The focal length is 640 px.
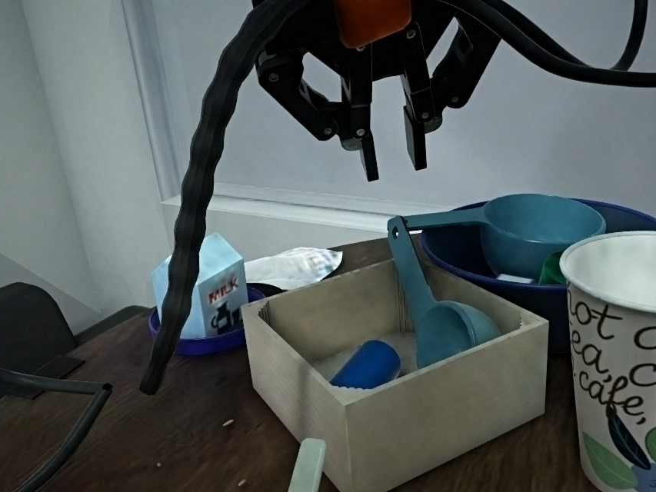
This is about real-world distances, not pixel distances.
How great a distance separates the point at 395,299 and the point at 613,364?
0.198 metres

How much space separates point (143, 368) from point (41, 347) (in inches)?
39.86

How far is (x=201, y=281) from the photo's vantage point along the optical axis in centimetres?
45.5

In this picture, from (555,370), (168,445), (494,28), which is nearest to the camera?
(494,28)

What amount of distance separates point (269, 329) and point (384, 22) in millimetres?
205

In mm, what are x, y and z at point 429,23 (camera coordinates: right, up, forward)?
(52, 113, 324)

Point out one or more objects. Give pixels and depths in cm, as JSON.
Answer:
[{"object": "purple-blue lid", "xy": [198, 347], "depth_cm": 46.7}, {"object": "blue scoop", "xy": [453, 325], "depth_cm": 40.7}]

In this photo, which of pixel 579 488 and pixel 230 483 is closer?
pixel 579 488

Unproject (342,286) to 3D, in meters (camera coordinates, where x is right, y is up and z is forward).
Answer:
(0.010, -0.028, 0.434)

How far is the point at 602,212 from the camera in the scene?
0.507 metres

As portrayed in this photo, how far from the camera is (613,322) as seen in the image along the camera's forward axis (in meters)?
0.268

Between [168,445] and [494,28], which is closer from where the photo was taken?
[494,28]

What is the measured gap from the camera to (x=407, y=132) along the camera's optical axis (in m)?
0.393

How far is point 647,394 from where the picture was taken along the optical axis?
0.272 metres

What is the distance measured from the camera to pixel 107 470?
1.186ft

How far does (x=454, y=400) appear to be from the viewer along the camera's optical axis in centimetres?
33.2

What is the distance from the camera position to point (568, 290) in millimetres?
294

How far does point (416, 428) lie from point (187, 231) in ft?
0.567
